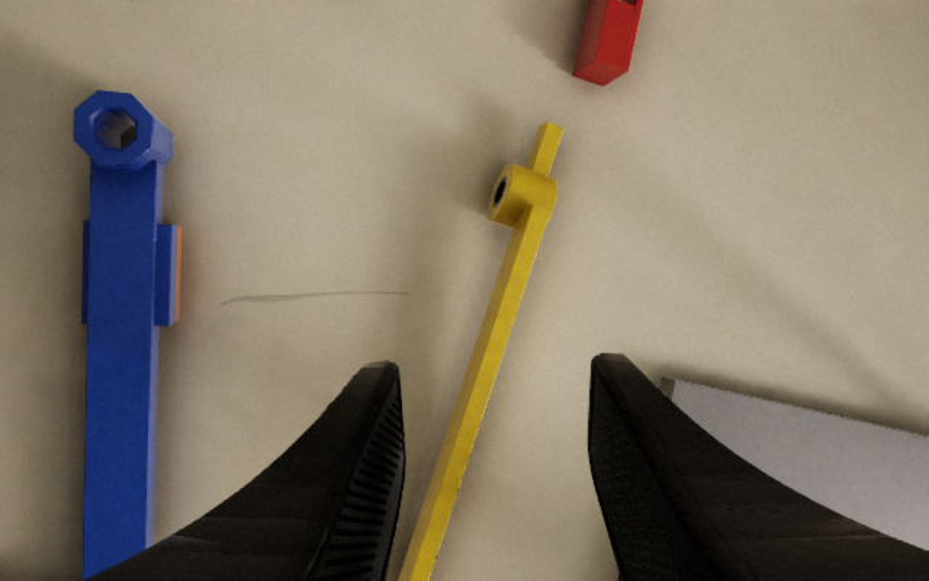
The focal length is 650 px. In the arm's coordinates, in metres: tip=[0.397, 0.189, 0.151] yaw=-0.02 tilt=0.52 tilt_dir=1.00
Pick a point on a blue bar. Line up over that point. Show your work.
Blue bar: pixel (113, 238)
Going straight down, the gripper lands at: (409, 350)
Gap right in the picture ≈ -0.082 m
Gap up in the picture ≈ 0.038 m
Picture right, in the arm's axes = (cos(yaw), sin(yaw)) = (cos(-0.02), sin(-0.02)) = (1.000, -0.020)
Picture up, in the arm's axes = (-sin(yaw), cos(yaw)) = (0.020, 1.000)
Move = gap right · picture right + gap up · picture up = -0.082 · (1.000, -0.020) + 0.038 · (0.020, 1.000) = (-0.081, 0.040) m
New position = tip + move = (0.397, 0.189) + (-0.081, 0.040) = (0.316, 0.229) m
Distance to move = √((-0.081)² + 0.040²) = 0.090 m
Lined up before the move (within 0.02 m)? 0.090 ≥ 0.02, so no
